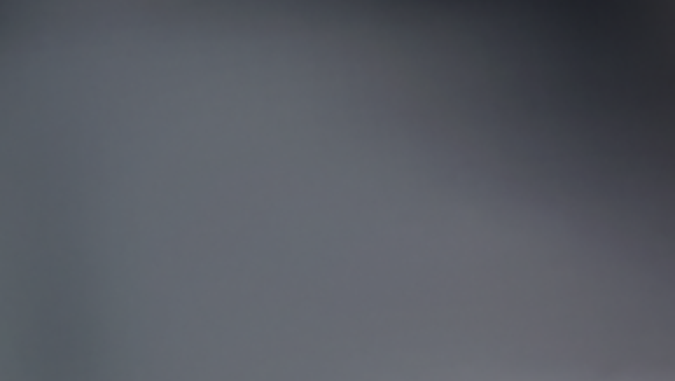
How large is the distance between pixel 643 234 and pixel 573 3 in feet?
0.174

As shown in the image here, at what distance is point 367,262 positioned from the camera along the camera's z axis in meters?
0.472

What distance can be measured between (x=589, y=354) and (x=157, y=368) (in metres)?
0.076

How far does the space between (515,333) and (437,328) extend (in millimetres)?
14

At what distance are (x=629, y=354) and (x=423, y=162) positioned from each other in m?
0.054

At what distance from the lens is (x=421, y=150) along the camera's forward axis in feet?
1.589

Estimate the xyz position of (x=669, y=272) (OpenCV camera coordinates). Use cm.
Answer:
(5.9, 1.5, 46.9)

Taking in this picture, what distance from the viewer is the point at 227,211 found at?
478 millimetres

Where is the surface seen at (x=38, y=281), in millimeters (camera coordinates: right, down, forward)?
(-54, 16, 471)

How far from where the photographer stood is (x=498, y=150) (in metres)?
0.484

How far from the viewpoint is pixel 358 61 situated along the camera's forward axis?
495 mm

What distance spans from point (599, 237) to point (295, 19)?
7.4 cm

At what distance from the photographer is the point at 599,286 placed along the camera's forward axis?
0.468 meters

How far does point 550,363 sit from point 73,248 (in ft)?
0.292

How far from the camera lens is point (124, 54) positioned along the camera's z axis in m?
0.497

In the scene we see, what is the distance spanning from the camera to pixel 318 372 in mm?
460

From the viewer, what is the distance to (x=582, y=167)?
1.580 ft

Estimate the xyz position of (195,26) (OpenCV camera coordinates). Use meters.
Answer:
(-0.027, -0.031, 0.501)
